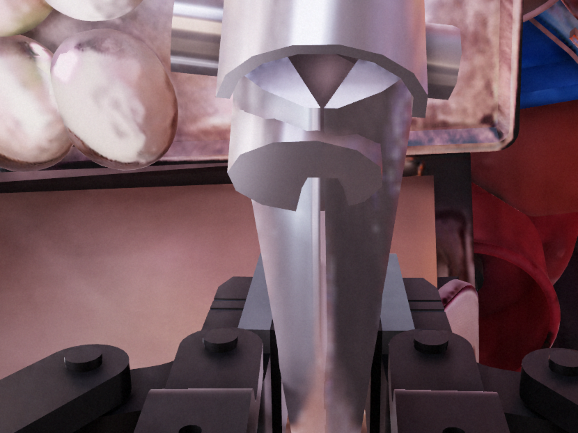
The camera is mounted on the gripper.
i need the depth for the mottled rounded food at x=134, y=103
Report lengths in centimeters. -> 49.9
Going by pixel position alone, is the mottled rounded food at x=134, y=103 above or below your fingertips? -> above
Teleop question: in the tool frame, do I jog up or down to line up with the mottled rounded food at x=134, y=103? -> down
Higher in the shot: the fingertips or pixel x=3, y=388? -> the fingertips
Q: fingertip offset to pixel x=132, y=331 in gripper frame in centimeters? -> left: 11.9 / down: 14.7 / forward: 29.4
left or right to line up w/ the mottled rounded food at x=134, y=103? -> left
